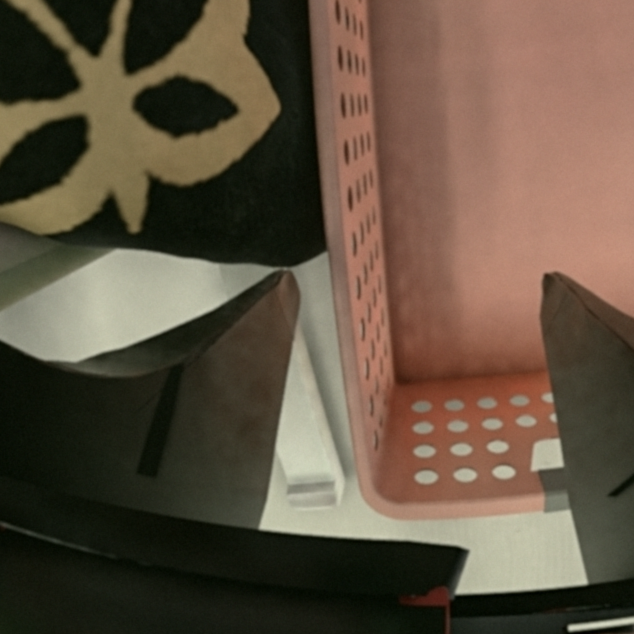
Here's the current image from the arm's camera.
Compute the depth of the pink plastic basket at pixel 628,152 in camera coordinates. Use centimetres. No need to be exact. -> 23 cm
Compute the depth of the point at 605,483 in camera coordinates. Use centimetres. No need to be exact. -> 10 cm
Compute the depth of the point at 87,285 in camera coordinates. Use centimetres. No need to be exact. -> 31 cm
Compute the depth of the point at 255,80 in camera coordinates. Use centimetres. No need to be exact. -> 14 cm
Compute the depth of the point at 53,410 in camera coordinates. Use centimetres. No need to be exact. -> 6 cm
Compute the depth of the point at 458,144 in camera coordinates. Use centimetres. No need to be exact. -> 24 cm
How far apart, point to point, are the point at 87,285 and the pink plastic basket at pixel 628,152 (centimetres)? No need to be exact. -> 28 cm
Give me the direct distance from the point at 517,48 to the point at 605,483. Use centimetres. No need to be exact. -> 19 cm
